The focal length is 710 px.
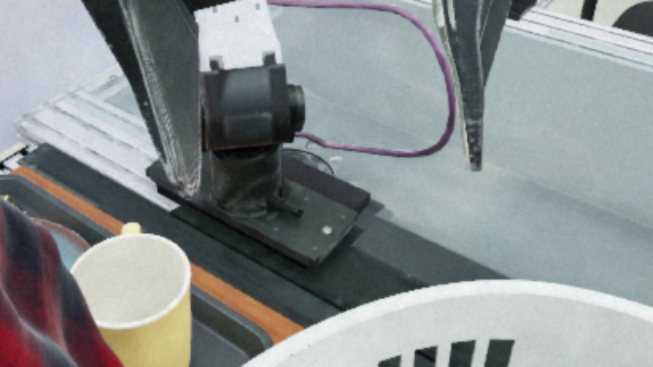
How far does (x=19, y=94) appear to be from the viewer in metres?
0.758

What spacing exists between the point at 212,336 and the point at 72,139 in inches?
12.27

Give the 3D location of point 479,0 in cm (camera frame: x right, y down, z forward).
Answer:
(4.0, -4.8, 18.7)

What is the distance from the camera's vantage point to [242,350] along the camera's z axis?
54.9 cm

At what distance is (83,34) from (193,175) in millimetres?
644

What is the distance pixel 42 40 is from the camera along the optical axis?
0.754 m

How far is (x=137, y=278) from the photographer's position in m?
0.519

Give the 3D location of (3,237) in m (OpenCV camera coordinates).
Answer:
(-0.124, 0.021, 0.265)

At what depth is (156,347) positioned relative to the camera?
1.523 feet

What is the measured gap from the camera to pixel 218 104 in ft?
1.748

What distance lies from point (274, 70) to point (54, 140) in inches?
12.88

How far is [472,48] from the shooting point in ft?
0.631

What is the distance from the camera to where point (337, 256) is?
62.6 centimetres

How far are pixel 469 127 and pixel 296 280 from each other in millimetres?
419
